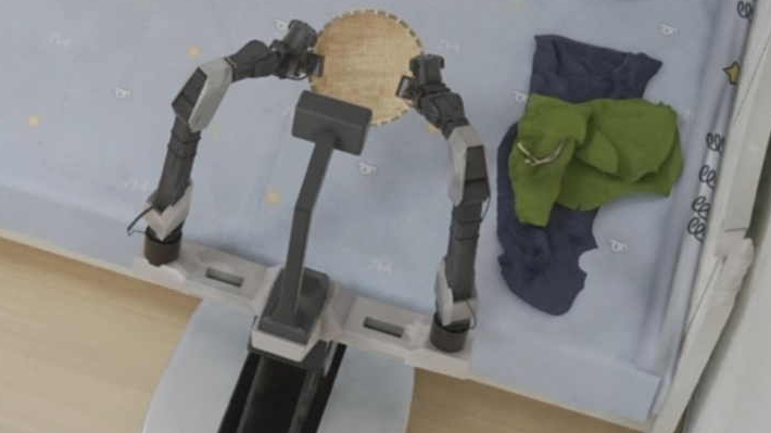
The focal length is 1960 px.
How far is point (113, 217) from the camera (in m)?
4.58
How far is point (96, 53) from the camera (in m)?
4.84
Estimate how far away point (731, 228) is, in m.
4.01
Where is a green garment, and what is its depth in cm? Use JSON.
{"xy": [640, 135], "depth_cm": 467.3}
